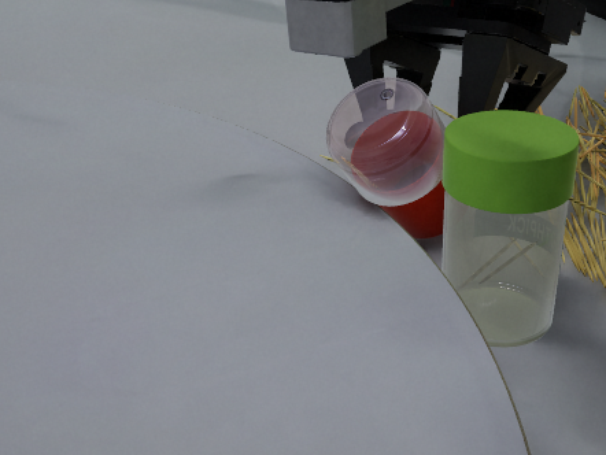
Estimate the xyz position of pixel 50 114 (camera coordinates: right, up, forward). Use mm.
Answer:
(-149, 66, 499)

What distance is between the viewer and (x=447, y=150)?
0.313 meters

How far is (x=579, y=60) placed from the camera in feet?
2.110

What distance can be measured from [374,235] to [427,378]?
0.316 ft

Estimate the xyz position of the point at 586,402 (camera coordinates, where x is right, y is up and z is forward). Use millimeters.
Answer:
(103, -63, 307)

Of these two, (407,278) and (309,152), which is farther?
(309,152)

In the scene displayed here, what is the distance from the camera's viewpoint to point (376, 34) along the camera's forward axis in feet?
1.076

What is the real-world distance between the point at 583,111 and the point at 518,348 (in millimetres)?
262

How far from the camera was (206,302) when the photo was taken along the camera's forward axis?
0.321 m

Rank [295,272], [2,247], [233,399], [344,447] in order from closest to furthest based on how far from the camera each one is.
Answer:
1. [344,447]
2. [233,399]
3. [295,272]
4. [2,247]

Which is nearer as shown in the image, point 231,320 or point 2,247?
point 231,320

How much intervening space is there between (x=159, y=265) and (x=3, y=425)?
99mm

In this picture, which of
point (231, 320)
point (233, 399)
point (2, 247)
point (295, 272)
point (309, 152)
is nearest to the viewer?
point (233, 399)

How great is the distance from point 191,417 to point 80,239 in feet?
0.427

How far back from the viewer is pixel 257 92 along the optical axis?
604 mm

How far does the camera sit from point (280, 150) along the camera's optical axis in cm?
44.2

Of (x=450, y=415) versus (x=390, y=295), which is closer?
(x=450, y=415)

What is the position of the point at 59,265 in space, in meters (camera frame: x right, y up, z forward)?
(-0.099, -0.015, 0.348)

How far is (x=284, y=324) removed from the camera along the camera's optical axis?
12.06 inches

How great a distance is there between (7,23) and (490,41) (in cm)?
57.3

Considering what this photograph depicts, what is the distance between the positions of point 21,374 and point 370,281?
131mm

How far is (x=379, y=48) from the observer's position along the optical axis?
1.307ft

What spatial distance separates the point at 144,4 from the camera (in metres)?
0.836
